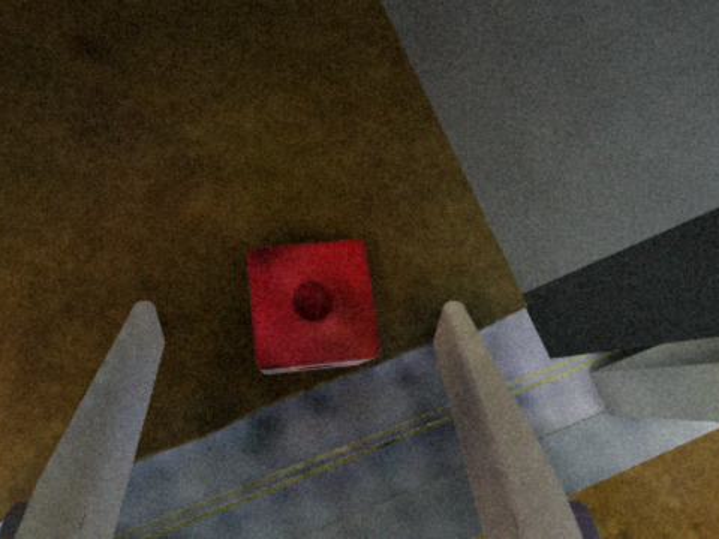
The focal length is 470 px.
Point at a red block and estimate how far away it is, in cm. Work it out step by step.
Position in the image: (334, 297)
Opposite edges: (307, 242), (319, 368)
Span in pixels = sqrt((319 - 307)**2 + (368 - 242)**2) = 127 px
Physical span ~ 3.5 cm
Depth = focal length * physical span / span in pixels = 470 * 3.5 / 127 = 13.0 cm
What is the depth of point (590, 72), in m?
0.110
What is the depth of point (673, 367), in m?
0.126
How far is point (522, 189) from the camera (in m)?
0.149
